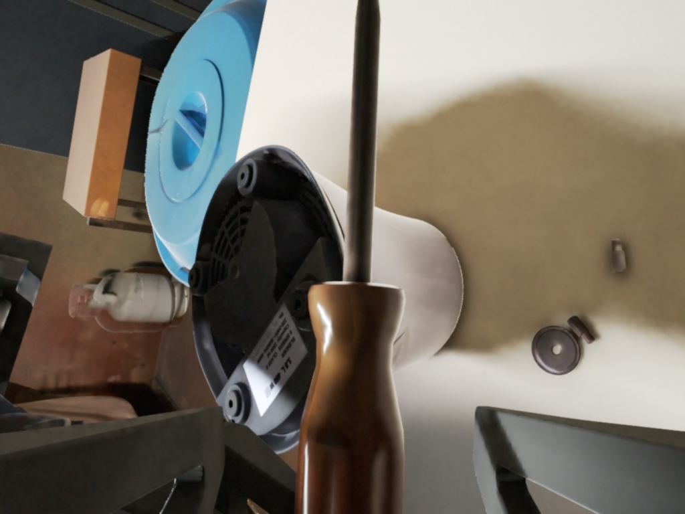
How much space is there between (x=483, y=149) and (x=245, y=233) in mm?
189

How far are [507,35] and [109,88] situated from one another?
1.57 m

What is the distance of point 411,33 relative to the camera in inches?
16.58

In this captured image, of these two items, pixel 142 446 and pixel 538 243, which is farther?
pixel 538 243

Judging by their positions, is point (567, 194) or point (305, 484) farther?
point (567, 194)

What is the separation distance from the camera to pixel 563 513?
0.925ft

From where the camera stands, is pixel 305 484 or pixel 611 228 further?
pixel 611 228

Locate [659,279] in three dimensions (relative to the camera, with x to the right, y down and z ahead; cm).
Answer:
(17.4, 1.2, 25.6)

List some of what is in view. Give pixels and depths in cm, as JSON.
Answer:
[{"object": "screwdriver", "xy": [350, 350], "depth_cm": 10.9}, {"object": "round metal washer", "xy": [556, 366], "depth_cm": 29.2}, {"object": "small stepped metal cylinder", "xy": [618, 253], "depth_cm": 26.7}]

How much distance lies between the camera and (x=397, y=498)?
10.6 centimetres

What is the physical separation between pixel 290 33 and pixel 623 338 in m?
0.51

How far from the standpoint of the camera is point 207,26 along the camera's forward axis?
2.737 feet

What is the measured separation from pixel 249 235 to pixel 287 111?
0.33 metres

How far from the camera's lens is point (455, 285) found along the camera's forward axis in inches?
13.53

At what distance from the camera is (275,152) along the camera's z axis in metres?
0.29

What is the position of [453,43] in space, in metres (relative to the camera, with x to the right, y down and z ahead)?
(0.091, -0.175, 0.383)

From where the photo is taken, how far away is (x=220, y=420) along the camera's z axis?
0.330ft

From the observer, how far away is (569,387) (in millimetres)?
287
